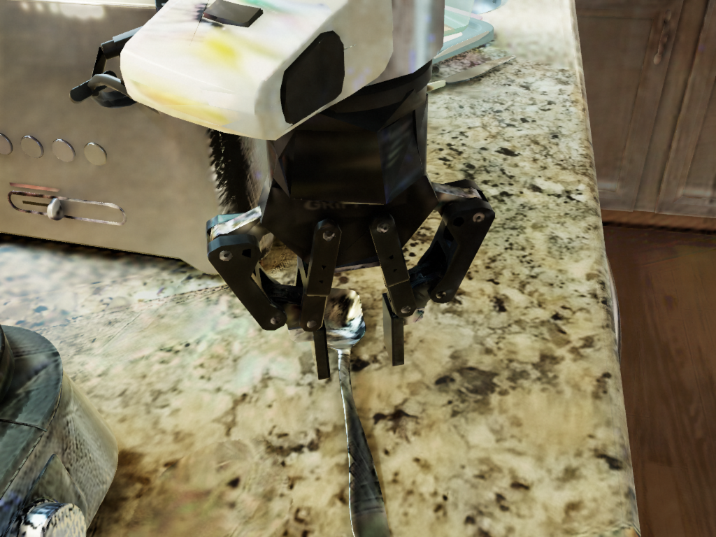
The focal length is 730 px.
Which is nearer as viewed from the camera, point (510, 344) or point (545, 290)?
point (510, 344)

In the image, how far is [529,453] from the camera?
1.254 feet

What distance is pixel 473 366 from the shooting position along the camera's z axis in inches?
17.07

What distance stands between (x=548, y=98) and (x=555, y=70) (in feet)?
0.24

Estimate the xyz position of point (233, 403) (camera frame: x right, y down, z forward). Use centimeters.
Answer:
(-7.1, 7.7, 41.5)

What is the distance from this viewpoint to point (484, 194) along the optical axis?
0.59 meters

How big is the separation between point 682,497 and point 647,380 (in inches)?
12.19

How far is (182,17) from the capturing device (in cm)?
24.7

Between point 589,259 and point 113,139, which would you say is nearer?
point 113,139

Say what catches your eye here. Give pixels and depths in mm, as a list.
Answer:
- dinner knife (470,75): 766 mm
- steel spoon (363,469): 371 mm

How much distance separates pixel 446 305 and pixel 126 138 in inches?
8.92

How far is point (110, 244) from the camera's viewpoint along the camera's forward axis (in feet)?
1.65

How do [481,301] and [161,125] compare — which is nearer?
[161,125]

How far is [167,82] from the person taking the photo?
9.20 inches

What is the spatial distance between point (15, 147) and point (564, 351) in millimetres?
371

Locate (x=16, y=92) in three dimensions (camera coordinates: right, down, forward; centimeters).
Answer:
(-20.8, -10.7, 44.7)

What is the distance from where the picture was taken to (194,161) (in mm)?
445

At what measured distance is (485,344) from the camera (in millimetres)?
448
